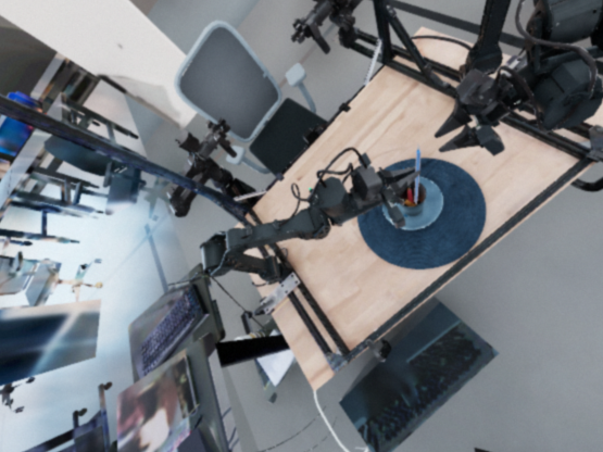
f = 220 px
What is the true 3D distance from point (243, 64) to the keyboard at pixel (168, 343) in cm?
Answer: 154.0 cm
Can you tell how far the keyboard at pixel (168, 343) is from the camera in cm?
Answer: 97.2 cm
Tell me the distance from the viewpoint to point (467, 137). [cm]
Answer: 41.7 cm
